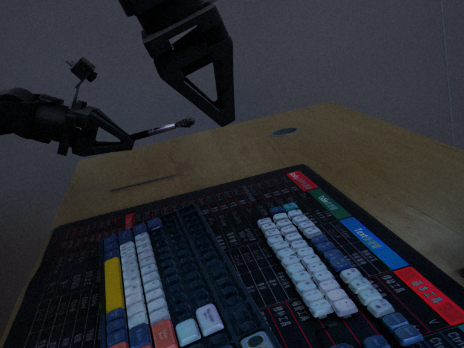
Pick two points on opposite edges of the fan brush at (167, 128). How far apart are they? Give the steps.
Real size ≈ 10.3 cm
Edges: (131, 139), (195, 120)
Size in the image = √((195 - 131)² + (139 - 120)²) = 67 px
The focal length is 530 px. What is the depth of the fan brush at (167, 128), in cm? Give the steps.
Depth = focal length × real size / size in the image = 530 × 10.3 / 67 = 81.5 cm
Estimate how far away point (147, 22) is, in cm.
43.9
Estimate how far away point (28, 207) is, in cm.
155.1
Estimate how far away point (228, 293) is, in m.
0.449
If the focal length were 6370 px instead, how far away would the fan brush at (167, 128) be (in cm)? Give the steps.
Depth = focal length × real size / size in the image = 6370 × 10.3 / 67 = 979.3 cm
